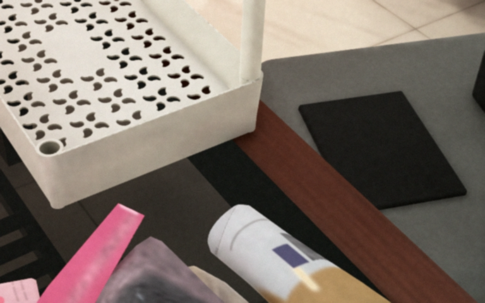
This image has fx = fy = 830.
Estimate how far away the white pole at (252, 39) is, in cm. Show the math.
True size ≈ 1.6 cm
Endpoints: (241, 39), (262, 40)
Size in pixels = √((262 − 241)² + (40 − 39)²) = 21 px
Depth = focal length × true size ÷ size in pixels = 830 × 1.6 ÷ 21 = 63.2 cm
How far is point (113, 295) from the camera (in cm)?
44.2
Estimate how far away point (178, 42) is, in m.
0.744
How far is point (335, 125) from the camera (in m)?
1.059
